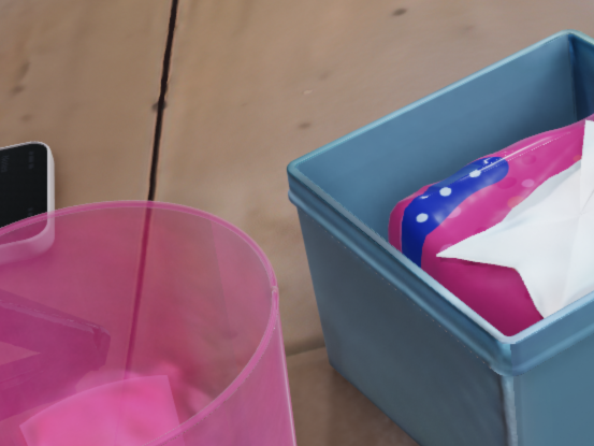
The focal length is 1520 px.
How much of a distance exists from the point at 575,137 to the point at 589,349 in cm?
10.5

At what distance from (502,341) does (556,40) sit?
15.6cm

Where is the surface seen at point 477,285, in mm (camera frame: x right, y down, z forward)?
(55, 19, 457)

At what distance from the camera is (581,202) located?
452mm

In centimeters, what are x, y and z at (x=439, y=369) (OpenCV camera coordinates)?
(4.2, 4.3, 44.2)

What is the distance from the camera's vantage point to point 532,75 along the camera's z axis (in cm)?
51.8

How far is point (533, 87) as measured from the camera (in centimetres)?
52.0

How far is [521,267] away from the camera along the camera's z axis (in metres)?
0.446

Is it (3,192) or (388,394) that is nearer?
(388,394)

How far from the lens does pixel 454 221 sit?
1.572ft

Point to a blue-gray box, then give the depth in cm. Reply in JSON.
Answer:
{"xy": [579, 435], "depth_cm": 43.5}

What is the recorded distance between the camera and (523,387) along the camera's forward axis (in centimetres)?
40.8

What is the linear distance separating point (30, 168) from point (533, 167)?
24.3 centimetres

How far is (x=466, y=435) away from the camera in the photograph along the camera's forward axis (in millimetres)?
448

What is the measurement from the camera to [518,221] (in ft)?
1.499

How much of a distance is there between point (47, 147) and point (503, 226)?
0.854ft

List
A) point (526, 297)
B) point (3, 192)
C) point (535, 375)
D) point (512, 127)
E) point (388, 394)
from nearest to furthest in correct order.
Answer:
point (535, 375)
point (526, 297)
point (388, 394)
point (512, 127)
point (3, 192)
